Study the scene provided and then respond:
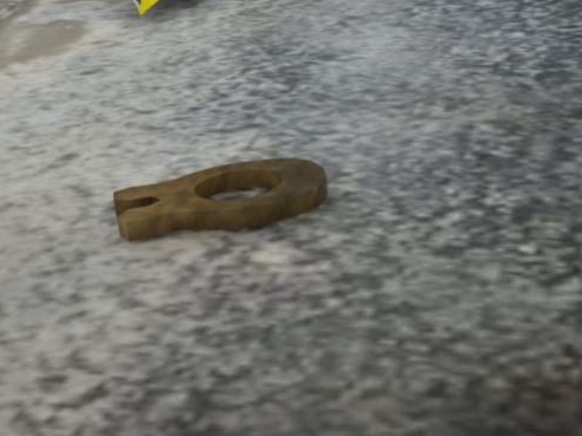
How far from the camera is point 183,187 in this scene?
27.2 centimetres

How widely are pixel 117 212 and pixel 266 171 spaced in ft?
0.124

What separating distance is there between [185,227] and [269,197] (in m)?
0.021

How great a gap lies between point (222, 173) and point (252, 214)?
2.2cm

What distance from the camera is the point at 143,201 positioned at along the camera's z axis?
269 mm

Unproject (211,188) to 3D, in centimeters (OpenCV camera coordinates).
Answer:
(-2.0, -0.7, 27.7)

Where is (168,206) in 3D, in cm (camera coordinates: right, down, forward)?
(-2.9, -0.3, 26.3)

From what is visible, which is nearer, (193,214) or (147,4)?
(193,214)

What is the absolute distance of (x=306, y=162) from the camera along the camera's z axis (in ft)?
0.914

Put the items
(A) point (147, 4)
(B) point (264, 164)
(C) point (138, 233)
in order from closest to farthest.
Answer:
(C) point (138, 233) < (B) point (264, 164) < (A) point (147, 4)

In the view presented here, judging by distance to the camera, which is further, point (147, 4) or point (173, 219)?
point (147, 4)

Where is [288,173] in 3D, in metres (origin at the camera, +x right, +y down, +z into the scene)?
(-0.001, -0.011, 0.274)

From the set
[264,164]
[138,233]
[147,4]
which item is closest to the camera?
[138,233]

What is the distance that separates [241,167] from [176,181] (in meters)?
0.017

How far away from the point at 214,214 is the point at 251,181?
23mm

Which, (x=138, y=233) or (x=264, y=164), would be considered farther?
(x=264, y=164)

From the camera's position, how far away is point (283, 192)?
0.869 ft

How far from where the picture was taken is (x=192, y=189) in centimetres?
27.0

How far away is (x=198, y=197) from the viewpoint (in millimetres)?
266

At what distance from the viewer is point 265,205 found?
0.852ft

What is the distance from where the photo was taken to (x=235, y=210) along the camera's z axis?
25.9 cm

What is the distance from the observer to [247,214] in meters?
0.260
